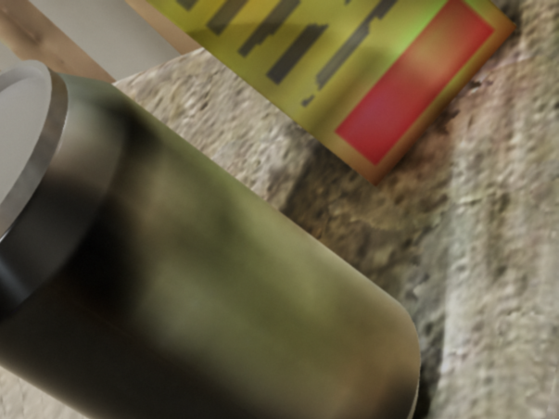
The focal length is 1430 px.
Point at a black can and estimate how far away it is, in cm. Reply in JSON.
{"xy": [83, 203], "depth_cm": 28.7}
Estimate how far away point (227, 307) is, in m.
0.307
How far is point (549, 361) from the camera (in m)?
0.330
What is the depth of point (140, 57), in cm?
184.8
